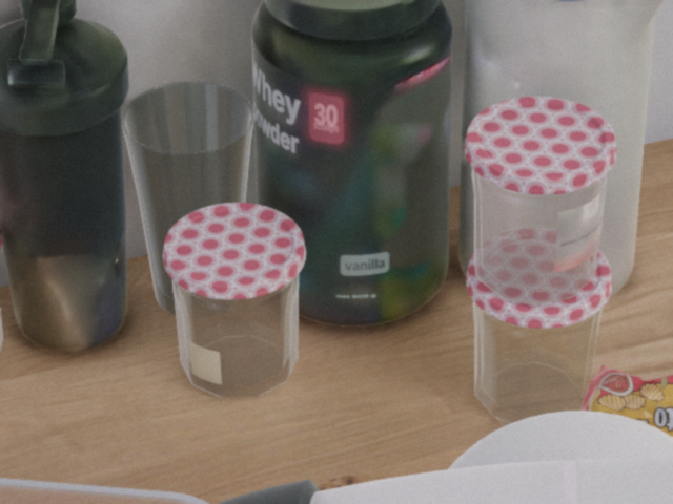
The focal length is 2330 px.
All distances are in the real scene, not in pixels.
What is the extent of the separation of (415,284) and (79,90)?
266 mm

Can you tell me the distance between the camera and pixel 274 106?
4.618 feet

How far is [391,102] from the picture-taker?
1.39 m

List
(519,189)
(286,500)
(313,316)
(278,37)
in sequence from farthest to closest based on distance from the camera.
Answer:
(313,316), (278,37), (519,189), (286,500)

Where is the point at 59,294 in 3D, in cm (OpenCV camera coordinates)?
(-17.1, 2.6, 143.5)

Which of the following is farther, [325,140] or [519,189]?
[325,140]

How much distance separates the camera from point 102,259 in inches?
56.31

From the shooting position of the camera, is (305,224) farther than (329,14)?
Yes

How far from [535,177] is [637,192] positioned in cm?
21.0

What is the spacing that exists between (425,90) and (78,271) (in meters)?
0.24

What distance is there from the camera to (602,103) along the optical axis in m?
1.40

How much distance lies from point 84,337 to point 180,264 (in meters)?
0.11

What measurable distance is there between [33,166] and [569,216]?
0.32m

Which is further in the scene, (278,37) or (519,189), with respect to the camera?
(278,37)

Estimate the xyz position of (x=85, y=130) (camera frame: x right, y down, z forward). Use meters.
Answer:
(-0.147, -0.071, 1.365)

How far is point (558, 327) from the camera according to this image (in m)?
1.35

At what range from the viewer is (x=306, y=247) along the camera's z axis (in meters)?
1.45

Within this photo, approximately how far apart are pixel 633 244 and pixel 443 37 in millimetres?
209

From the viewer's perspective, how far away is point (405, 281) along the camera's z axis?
147.2 cm

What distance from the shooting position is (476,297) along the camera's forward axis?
136.7cm

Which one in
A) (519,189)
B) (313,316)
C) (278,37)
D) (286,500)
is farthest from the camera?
(313,316)

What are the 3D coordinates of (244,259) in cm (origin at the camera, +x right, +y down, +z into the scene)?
(-5.5, 0.5, 139.1)

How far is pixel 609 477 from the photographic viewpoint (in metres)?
0.56
